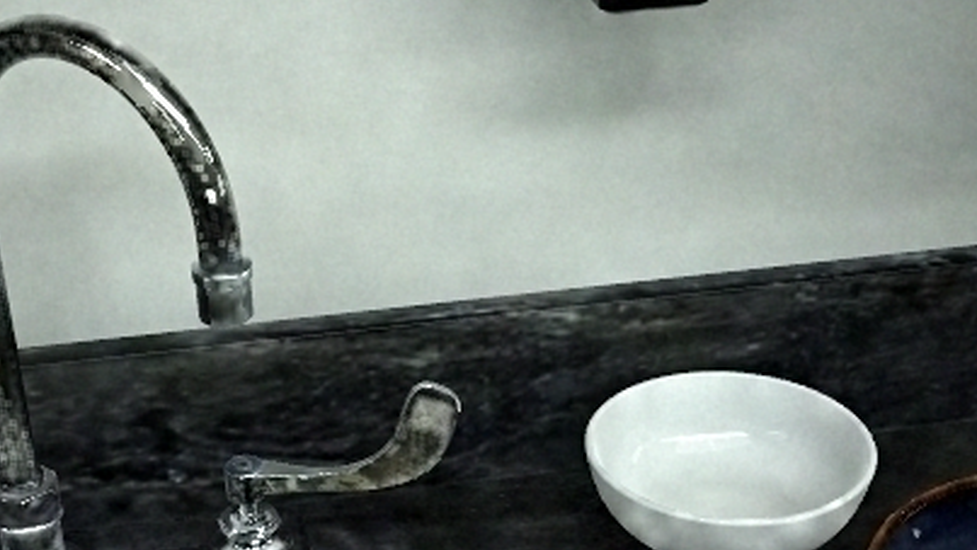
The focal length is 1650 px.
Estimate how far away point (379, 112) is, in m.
0.779
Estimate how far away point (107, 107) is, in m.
0.756
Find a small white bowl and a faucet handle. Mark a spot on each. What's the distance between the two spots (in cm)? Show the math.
Small white bowl: pixel (689, 480), depth ≈ 85.0 cm
Faucet handle: pixel (430, 413), depth ≈ 74.1 cm
Offset across the image ≈ 14.0 cm
Depth offset = 85.0 - 74.1 = 10.9 cm
Distance = sqrt(offset across the image^2 + depth offset^2) = sqrt(14.0^2 + 10.9^2) = 17.7 cm
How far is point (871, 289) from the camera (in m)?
0.853
